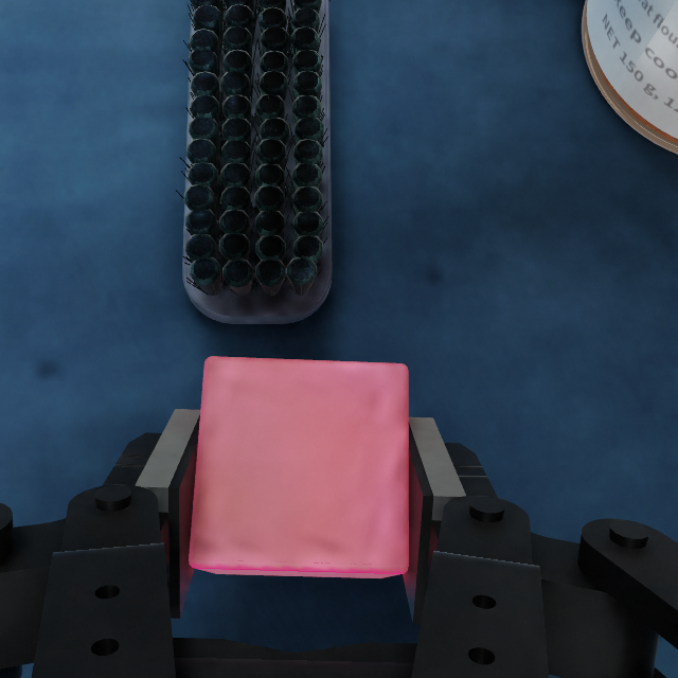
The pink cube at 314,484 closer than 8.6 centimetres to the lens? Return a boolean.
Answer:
False
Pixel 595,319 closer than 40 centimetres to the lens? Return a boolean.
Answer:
True
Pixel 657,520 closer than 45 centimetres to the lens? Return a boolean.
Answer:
True
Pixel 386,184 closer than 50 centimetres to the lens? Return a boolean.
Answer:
True
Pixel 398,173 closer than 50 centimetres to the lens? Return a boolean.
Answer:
True
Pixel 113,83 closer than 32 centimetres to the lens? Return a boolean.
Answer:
True
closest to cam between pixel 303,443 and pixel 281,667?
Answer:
Pixel 281,667.
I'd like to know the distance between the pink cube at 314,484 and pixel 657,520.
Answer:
10.5 centimetres.
